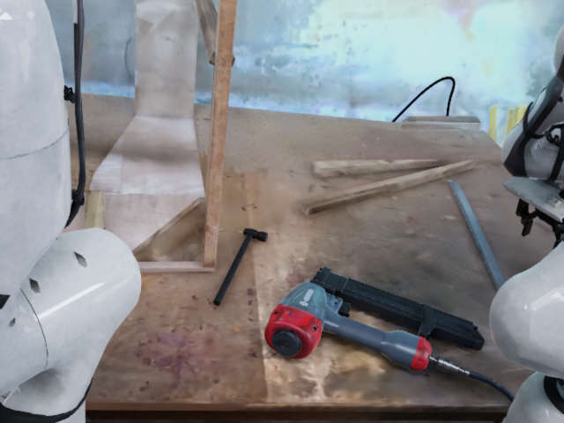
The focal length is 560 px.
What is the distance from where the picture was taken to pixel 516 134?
995 millimetres

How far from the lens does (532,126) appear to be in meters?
0.925

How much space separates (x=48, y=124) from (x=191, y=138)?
126.2 cm

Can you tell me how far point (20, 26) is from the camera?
342 mm

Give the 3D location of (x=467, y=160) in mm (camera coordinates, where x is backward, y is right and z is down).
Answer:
(-1732, 572, -156)

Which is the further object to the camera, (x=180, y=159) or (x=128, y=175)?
(x=180, y=159)

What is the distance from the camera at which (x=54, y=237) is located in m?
0.431

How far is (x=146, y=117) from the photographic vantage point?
67.40 inches

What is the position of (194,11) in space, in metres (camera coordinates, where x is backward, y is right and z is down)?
(-1.592, -0.249, -0.566)

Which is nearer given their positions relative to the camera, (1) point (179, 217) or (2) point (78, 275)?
(2) point (78, 275)

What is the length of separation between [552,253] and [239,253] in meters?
0.695

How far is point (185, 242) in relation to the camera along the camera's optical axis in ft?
3.671

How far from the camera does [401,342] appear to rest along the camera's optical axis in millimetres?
969

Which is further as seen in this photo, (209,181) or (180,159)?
(180,159)

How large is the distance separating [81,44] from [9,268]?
0.170 metres

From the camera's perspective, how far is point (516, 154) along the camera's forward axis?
99.9cm

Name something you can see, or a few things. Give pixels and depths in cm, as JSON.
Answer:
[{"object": "wooden block", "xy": [97, 211], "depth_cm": 120.4}, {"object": "metal ruler", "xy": [488, 255], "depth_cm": 133.6}, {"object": "wooden triangular gusset plate", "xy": [174, 237], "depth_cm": 110.7}, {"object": "thin wooden strip", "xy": [372, 190], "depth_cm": 148.3}]

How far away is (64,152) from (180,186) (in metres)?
0.986
